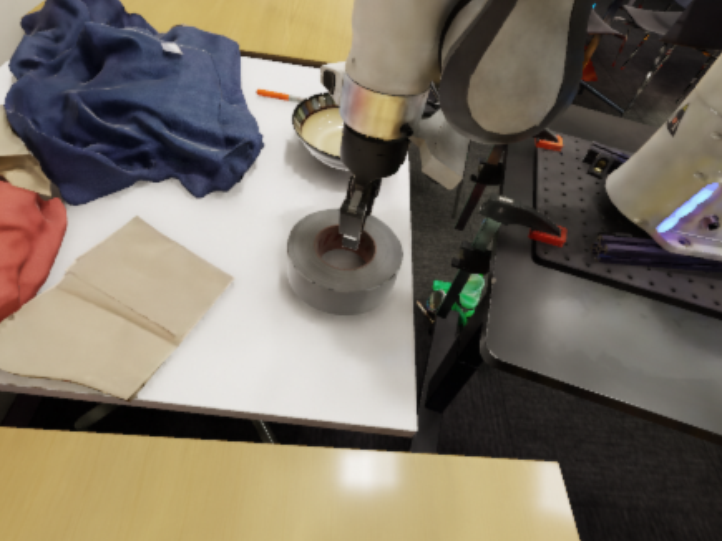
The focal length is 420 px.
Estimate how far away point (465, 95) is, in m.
0.31
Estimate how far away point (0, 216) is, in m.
0.46
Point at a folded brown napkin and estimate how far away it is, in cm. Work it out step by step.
Location: (108, 312)
Opposite edges: (46, 379), (168, 237)
Size in pixels = √((168 − 46)² + (379 − 237)²) = 187 px
True size ≈ 21.8 cm
Distance = focal length × true size ÷ size in pixels = 420 × 21.8 ÷ 187 = 49.0 cm
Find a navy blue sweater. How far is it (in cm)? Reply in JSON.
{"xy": [133, 82], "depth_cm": 71.4}
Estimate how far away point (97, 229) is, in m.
0.57
